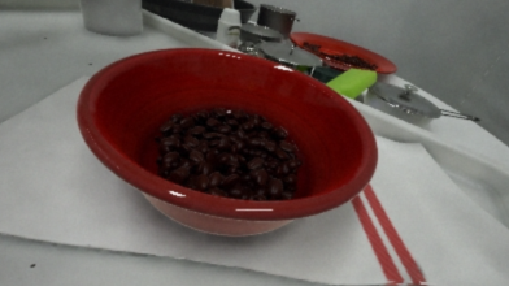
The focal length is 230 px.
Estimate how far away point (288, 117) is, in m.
0.20
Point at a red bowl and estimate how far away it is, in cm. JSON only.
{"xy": [111, 117], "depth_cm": 11.7}
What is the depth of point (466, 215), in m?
0.15
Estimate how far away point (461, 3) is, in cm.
63.1
